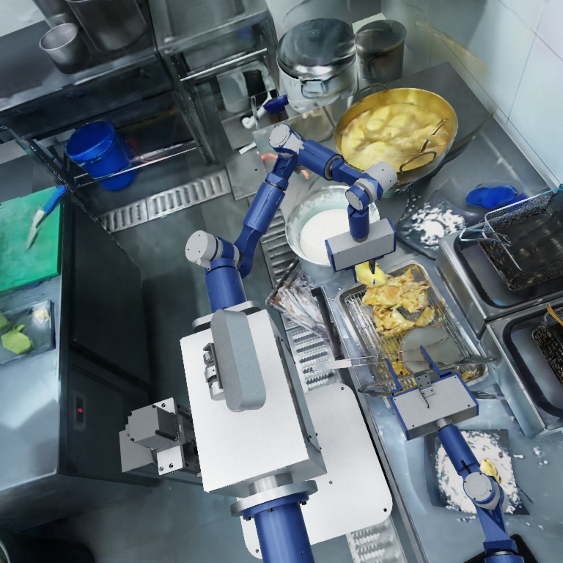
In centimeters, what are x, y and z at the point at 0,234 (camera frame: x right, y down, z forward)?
(-115.6, -19.1, 179.0)

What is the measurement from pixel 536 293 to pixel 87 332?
1.513 meters

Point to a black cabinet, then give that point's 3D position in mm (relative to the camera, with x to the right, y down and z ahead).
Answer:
(110, 306), at (-755, 108, 1920)

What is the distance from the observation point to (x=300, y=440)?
2.324 ft

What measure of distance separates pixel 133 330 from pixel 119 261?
363 millimetres

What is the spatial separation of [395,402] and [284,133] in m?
0.647

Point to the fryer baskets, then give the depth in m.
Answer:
[528,252], 1.138 m

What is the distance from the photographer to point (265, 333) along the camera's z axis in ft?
2.663

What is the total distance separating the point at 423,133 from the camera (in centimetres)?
141.6

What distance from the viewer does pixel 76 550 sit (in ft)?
6.213

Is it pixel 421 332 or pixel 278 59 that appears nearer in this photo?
pixel 421 332

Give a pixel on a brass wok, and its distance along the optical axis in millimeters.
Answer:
(398, 141), 1418 millimeters

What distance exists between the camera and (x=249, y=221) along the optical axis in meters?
1.045

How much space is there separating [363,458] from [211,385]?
1.168 meters

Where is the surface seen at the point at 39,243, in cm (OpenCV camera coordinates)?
(-95.5, -15.2, 172.1)

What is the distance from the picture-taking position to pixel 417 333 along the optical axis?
1.199 metres

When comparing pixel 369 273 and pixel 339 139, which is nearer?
pixel 369 273

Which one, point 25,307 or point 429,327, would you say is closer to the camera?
point 429,327

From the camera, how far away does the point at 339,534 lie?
152.1 centimetres

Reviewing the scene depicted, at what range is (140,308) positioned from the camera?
7.361 ft

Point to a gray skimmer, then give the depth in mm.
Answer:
[443, 351], 1183 mm
